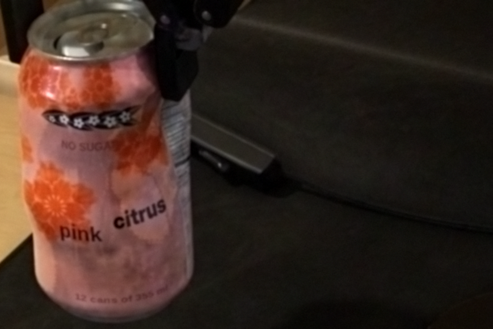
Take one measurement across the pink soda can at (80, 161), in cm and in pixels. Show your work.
True size ~ 6.8 cm
Opposite edges: (21, 163), (189, 158)
Size in pixels = sqrt((189 - 21)**2 + (163 - 158)**2) = 168 px
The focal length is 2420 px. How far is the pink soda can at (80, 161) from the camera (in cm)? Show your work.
Distance = focal length * true size / size in pixels = 2420 * 6.8 / 168 = 98.0 cm
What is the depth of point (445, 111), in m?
1.186
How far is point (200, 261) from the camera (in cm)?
112.4
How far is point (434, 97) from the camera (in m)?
1.195
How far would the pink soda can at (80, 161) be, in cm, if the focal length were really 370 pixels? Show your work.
Distance = focal length * true size / size in pixels = 370 * 6.8 / 168 = 15.0 cm
